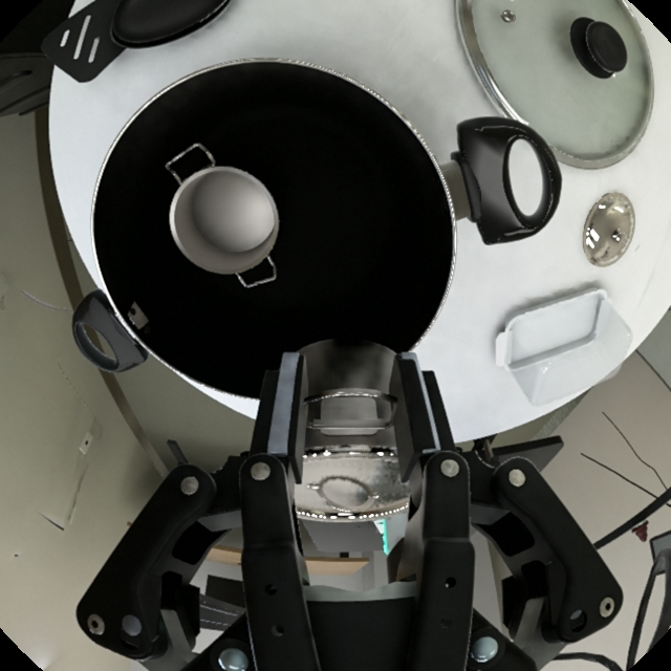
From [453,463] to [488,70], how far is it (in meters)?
0.269

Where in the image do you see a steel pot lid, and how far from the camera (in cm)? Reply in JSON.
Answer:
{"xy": [604, 222], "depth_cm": 22.4}

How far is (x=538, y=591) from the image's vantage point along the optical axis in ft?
0.165

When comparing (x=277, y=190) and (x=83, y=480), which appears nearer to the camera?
(x=277, y=190)

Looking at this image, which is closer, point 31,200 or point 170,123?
point 170,123

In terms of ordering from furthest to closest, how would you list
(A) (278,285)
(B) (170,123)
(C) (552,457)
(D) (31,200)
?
1. (D) (31,200)
2. (C) (552,457)
3. (A) (278,285)
4. (B) (170,123)

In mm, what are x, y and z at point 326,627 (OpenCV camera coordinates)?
(-2, 60, 43)

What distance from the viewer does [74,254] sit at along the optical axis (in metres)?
1.022

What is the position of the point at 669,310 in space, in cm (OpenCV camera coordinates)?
(167.7, -12.4, 87.4)

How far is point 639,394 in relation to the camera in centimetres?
106.3

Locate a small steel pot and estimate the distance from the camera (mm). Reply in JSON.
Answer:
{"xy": [215, 218], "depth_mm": 244}

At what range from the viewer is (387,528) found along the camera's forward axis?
555mm

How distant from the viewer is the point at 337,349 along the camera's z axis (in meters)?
0.148

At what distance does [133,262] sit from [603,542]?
1.047 meters

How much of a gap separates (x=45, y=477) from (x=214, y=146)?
161.6 centimetres

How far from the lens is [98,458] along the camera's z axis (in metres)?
1.311

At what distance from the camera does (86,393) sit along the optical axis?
4.079 feet

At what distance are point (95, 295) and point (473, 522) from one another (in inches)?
10.81

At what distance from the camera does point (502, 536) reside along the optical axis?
7.0cm

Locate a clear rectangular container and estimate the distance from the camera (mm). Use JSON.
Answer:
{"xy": [557, 337], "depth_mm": 258}
